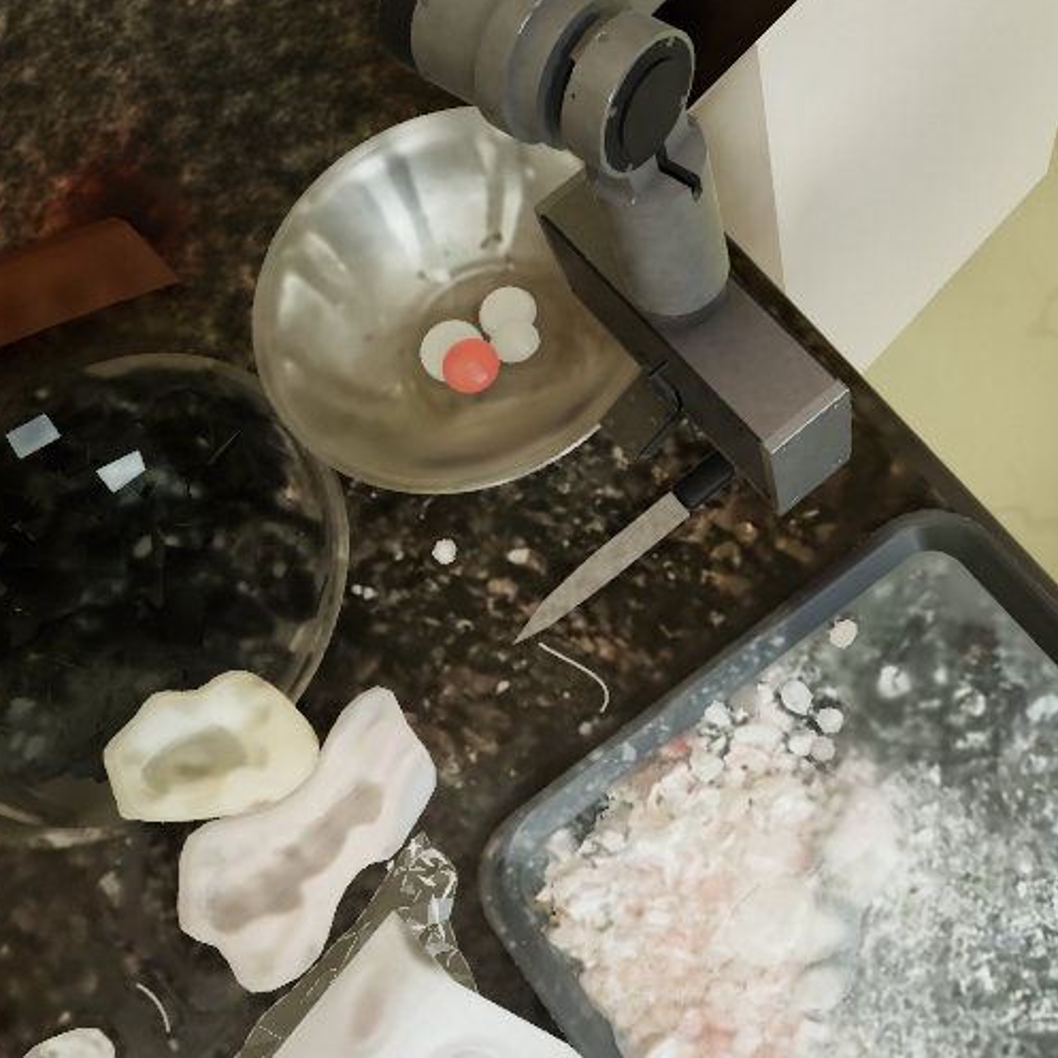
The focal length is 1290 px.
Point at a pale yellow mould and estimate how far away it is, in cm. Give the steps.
Location: (184, 744)
Edge pixels: (110, 780), (306, 721)
Apparent span = √((306 − 110)² + (780 − 721)²) = 205 px
Real span ≈ 10.3 cm
Distance from the camera = focal length × real span / apparent span = 1290 × 10.3 / 205 = 64.8 cm
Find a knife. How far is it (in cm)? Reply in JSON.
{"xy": [580, 586], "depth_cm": 71.5}
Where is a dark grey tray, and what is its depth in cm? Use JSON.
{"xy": [984, 716], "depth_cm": 65.2}
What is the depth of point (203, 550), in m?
0.74
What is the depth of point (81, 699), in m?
0.72
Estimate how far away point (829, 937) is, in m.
0.62
